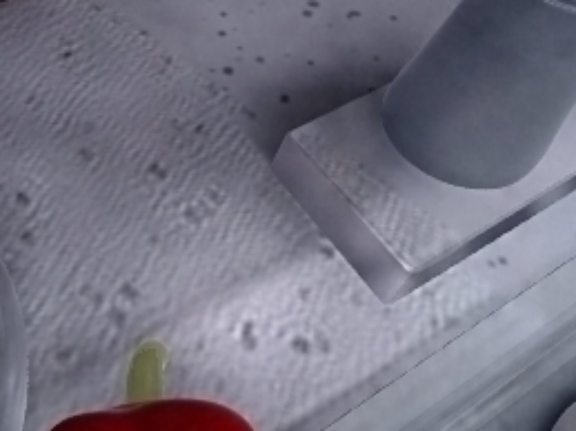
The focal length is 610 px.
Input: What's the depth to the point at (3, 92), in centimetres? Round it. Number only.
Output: 18
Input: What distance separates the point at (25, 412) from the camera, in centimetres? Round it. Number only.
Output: 14
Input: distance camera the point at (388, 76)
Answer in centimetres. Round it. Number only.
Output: 22
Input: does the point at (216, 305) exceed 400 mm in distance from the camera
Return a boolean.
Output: false
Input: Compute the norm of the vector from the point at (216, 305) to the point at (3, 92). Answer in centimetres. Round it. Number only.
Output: 10
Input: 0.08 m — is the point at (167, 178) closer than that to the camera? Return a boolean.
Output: false
